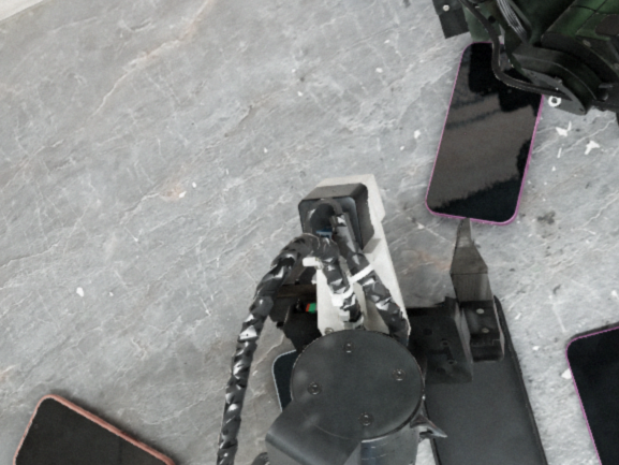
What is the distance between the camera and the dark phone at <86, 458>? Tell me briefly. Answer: I'd say 63.6 centimetres.
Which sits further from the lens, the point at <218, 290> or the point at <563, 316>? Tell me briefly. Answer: It would be the point at <218, 290>.
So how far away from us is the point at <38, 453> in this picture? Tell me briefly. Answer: I'd estimate 65.3 centimetres.
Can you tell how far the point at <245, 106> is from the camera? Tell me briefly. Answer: Roughly 68.8 centimetres.
